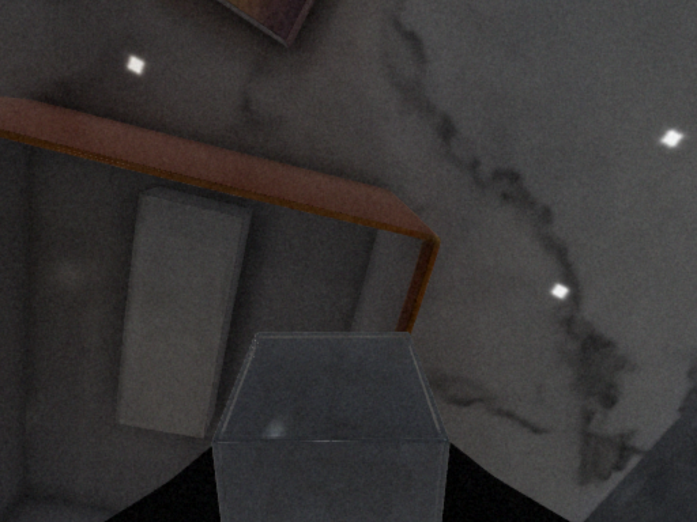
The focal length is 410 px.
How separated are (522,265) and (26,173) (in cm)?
29.5

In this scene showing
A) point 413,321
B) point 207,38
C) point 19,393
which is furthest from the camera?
point 19,393

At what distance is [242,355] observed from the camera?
26.6 cm

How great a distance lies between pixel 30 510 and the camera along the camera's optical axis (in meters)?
0.282

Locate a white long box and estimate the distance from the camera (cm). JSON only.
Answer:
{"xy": [173, 360], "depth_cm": 23.6}

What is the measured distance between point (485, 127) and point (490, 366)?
15.6 centimetres

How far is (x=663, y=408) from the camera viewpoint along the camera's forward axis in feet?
0.984

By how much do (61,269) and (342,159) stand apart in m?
0.182

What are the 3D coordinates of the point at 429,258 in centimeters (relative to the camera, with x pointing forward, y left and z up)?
(13.6, -2.7, 0.1)

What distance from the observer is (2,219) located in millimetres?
212

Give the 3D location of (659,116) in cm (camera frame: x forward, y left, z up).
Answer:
(23.8, -17.4, 8.1)

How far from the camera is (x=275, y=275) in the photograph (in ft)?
0.820

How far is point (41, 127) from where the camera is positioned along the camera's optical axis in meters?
0.140

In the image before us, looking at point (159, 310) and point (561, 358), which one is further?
point (561, 358)

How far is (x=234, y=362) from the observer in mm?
267

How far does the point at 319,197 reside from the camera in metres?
0.149

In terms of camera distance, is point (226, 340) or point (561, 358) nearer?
point (226, 340)

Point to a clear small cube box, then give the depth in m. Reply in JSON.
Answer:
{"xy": [317, 518], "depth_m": 0.078}

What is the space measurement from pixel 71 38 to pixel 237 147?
99mm
